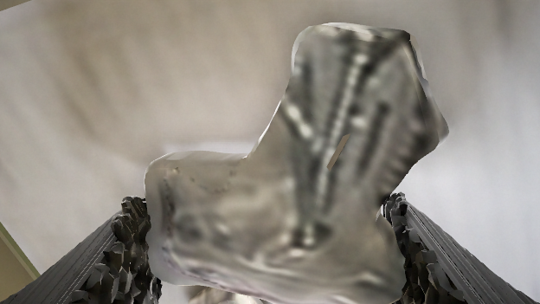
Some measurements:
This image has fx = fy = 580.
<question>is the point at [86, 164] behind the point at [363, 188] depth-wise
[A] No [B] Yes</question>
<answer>B</answer>
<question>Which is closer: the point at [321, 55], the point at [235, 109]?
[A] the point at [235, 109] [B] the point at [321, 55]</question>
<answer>B</answer>
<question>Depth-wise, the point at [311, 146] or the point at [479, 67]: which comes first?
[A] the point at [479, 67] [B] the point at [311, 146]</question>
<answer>B</answer>
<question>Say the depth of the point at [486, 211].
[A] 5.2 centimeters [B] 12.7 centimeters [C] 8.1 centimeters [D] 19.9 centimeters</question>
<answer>B</answer>
